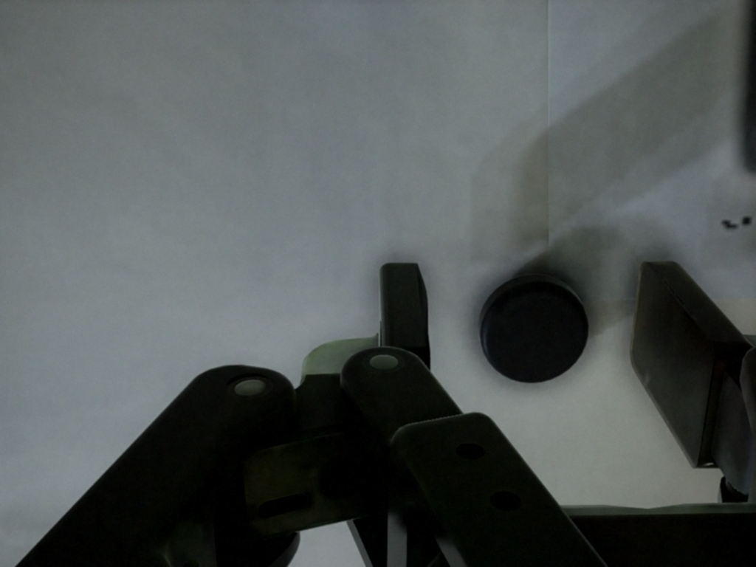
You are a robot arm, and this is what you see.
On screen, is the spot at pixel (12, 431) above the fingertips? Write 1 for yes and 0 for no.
0

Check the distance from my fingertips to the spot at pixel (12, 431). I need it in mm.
roughly 110 millimetres

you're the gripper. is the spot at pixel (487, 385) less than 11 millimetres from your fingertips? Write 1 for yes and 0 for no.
0

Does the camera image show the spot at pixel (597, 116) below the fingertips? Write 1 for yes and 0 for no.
0

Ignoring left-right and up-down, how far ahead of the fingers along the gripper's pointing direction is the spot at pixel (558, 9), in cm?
roughly 0.9 centimetres

